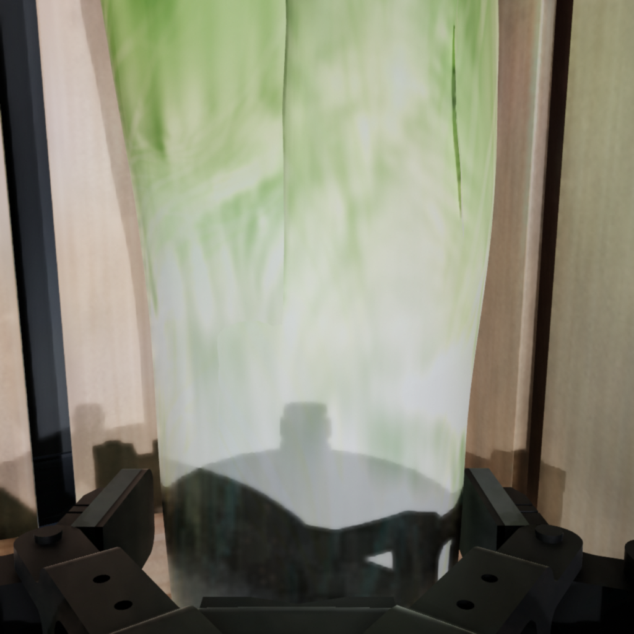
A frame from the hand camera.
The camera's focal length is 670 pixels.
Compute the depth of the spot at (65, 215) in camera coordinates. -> 0.210 m.
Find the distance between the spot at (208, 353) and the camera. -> 0.133 m.
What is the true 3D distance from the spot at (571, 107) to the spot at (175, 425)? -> 0.128 m.
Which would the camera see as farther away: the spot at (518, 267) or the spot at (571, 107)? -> The spot at (518, 267).
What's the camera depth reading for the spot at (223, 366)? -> 0.132 m.
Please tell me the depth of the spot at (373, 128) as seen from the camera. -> 0.132 m.
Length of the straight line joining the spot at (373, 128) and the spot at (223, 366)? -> 0.056 m.
